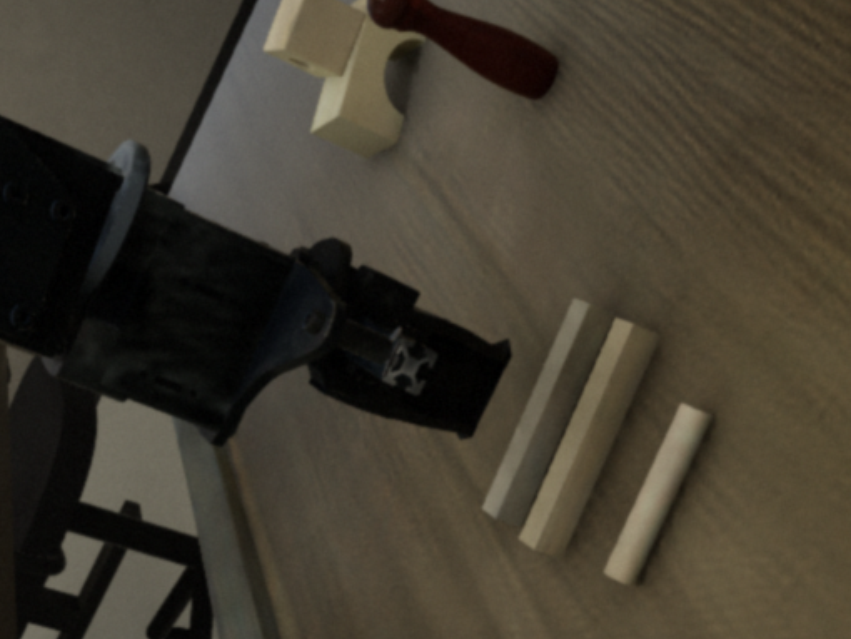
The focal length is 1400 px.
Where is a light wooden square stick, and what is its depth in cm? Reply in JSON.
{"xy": [578, 469], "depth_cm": 39.2}
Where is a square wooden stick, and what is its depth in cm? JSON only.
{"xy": [588, 334], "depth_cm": 41.1}
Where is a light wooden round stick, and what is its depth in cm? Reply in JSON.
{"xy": [641, 533], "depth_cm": 36.0}
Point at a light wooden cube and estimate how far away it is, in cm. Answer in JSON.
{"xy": [322, 47], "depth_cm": 59.3}
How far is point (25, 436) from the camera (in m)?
2.280
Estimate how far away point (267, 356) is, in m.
0.330
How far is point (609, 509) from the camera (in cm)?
38.6
